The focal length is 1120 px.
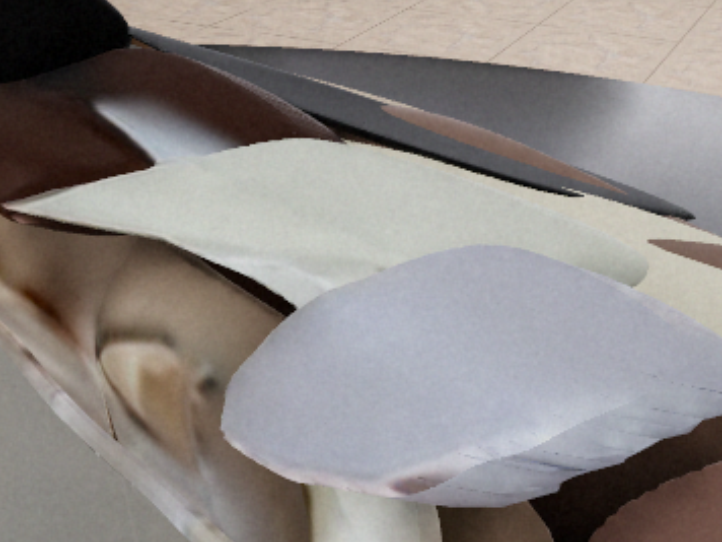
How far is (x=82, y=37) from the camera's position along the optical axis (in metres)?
0.234

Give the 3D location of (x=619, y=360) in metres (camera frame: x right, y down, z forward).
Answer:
(0.028, 0.010, 0.120)

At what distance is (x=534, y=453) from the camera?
10.9 cm

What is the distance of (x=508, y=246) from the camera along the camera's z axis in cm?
14.7

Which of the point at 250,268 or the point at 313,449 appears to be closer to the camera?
the point at 313,449

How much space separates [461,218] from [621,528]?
48 millimetres

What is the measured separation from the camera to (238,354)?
0.159 m

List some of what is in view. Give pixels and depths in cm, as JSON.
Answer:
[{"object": "pale fabric offcut", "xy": [439, 417], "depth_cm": 11.4}, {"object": "cream fabric offcut", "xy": [366, 228], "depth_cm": 15.9}]

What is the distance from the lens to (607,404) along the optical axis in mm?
113

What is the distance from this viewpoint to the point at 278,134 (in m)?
0.196

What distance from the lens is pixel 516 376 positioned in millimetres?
119

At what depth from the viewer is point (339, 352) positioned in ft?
0.422

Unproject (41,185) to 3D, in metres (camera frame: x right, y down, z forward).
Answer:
(-0.049, -0.013, 0.183)

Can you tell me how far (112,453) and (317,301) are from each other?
0.030m

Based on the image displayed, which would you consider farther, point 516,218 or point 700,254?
point 700,254

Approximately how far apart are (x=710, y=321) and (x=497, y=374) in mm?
67

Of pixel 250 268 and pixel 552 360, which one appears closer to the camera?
pixel 552 360
